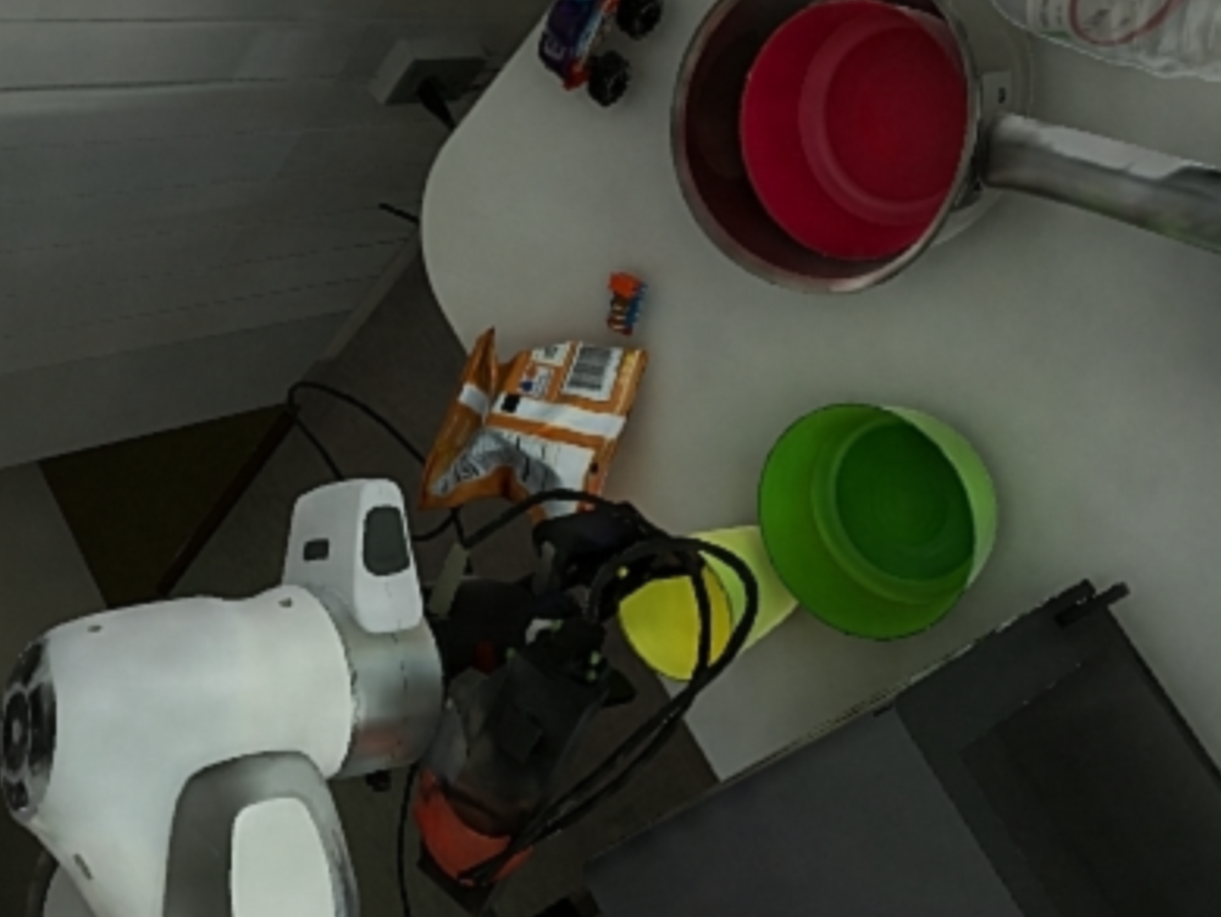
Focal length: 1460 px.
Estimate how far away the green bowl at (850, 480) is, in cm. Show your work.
Actual span ≈ 11.9 cm
Edge pixels: (758, 522), (995, 522)
Span in pixels = 995 - 758 = 237 px
Depth = focal length × actual span / span in pixels = 1460 × 11.9 / 237 = 73.3 cm
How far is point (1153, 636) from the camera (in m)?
0.671
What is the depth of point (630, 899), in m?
0.663
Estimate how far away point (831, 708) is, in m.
0.810
